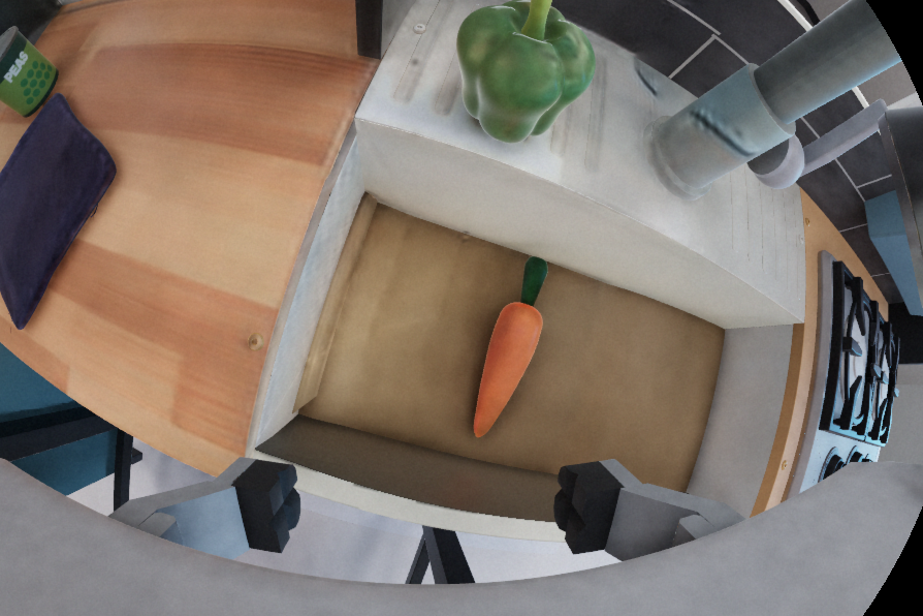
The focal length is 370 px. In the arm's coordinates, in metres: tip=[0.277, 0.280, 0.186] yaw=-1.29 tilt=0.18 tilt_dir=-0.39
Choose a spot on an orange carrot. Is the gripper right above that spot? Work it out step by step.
Orange carrot: pixel (519, 329)
Spot straight below the gripper: (401, 398)
Offset right in the picture ≈ 0.068 m
Offset up in the picture ≈ 0.045 m
Picture right, in the arm's axes = (cos(yaw), sin(yaw)) = (cos(-1.29), sin(-1.29)) = (0.277, -0.961)
Picture up, in the arm's axes = (-sin(yaw), cos(yaw)) = (0.961, 0.277)
Move = offset right · picture right + offset up · picture up = 0.068 · (0.277, -0.961) + 0.045 · (0.961, 0.277) = (0.062, -0.053) m
Target = tip + move = (0.277, 0.280) + (0.062, -0.053) = (0.339, 0.227) m
Distance to move = √(0.062² + (-0.053)²) = 0.082 m
Lined up (within 0.02 m)? 0.082 ≥ 0.02, so no
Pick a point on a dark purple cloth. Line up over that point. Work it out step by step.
Dark purple cloth: pixel (57, 150)
Spot straight below the gripper: (401, 398)
Offset right in the picture ≈ -0.199 m
Offset up in the picture ≈ 0.132 m
Picture right, in the arm's axes = (cos(yaw), sin(yaw)) = (cos(-1.29), sin(-1.29)) = (0.277, -0.961)
Picture up, in the arm's axes = (-sin(yaw), cos(yaw)) = (0.961, 0.277)
Move = offset right · picture right + offset up · picture up = -0.199 · (0.277, -0.961) + 0.132 · (0.961, 0.277) = (0.072, 0.228) m
Target = tip + move = (0.277, 0.280) + (0.072, 0.228) = (0.349, 0.508) m
Distance to move = √(0.072² + 0.228²) = 0.239 m
Lined up already (within 0.02 m)? 0.239 ≥ 0.02, so no
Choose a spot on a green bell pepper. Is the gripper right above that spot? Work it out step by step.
Green bell pepper: pixel (531, 88)
Spot straight below the gripper: (401, 398)
Offset right in the picture ≈ 0.031 m
Offset up in the picture ≈ 0.115 m
Picture right, in the arm's axes = (cos(yaw), sin(yaw)) = (cos(-1.29), sin(-1.29)) = (0.277, -0.961)
Picture up, in the arm's axes = (-sin(yaw), cos(yaw)) = (0.961, 0.277)
Move = offset right · picture right + offset up · picture up = 0.031 · (0.277, -0.961) + 0.115 · (0.961, 0.277) = (0.119, 0.002) m
Target = tip + move = (0.277, 0.280) + (0.119, 0.002) = (0.396, 0.282) m
Distance to move = √(0.119² + 0.002²) = 0.119 m
Lined up (within 0.02 m)? 0.119 ≥ 0.02, so no
